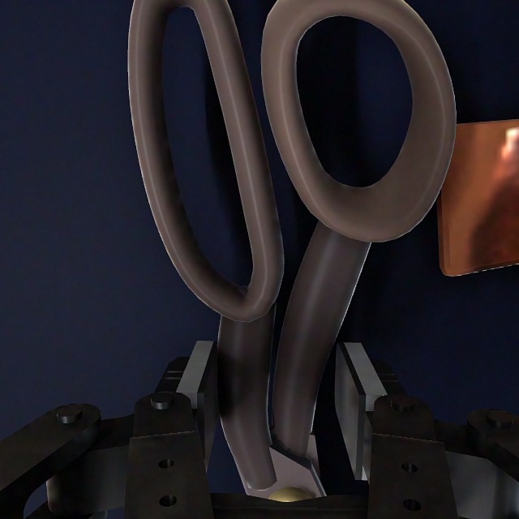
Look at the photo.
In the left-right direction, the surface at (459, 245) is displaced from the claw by 2.3 inches to the right.
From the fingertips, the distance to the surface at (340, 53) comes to 4.1 inches.
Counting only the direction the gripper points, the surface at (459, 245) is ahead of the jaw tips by 0.9 inches.
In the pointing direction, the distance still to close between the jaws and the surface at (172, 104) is 1.2 inches.
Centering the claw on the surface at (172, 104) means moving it 1.4 inches to the left and 3.2 inches up.
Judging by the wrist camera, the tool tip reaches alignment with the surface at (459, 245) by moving up.
